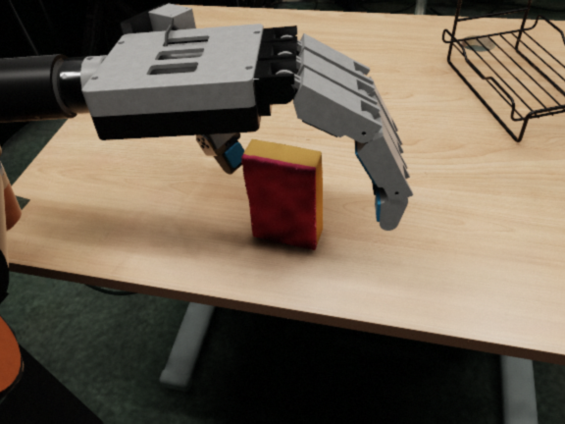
Checking the black wire rack at (526, 10) against the spot at pixel (329, 330), the one with less depth is the black wire rack at (526, 10).
Measured from the camera, the spot at pixel (436, 174) is 59 cm away.
The spot at pixel (213, 137) lies at roughly 48 cm from the camera.
In this image, the depth of the spot at pixel (190, 403) is roughly 107 cm.
The distance from the camera to the spot at pixel (249, 336) minus the distance to the spot at pixel (334, 257) comes out to 66 cm.
The scene depth at the spot at pixel (149, 164) is 63 cm.
The black wire rack at (526, 10) and the spot at pixel (213, 137) are 50 cm apart.
